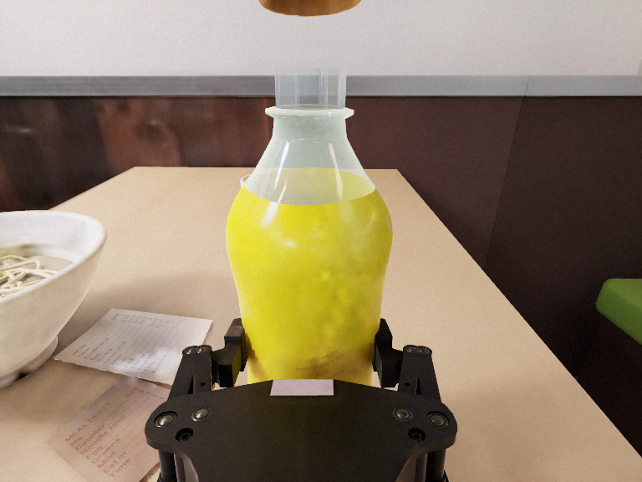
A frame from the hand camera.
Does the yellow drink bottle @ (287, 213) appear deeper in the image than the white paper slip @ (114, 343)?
no
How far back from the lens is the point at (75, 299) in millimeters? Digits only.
275
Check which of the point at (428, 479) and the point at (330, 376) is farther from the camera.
point at (330, 376)
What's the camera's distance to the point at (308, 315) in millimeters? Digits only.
127
